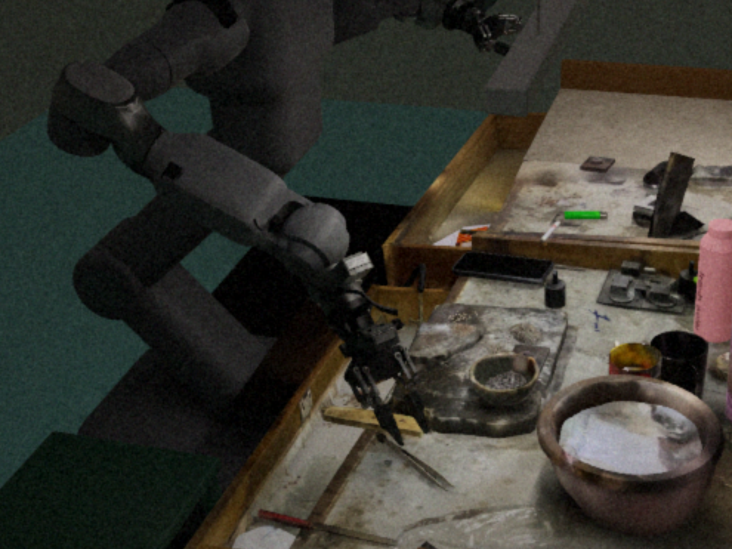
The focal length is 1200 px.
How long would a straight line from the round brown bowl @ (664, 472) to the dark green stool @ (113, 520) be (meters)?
roughly 1.03 metres
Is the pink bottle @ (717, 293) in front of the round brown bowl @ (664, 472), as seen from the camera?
no
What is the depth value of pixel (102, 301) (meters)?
roughly 2.45 metres
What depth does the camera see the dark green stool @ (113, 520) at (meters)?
roughly 2.04 metres
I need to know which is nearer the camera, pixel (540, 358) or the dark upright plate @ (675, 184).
pixel (540, 358)
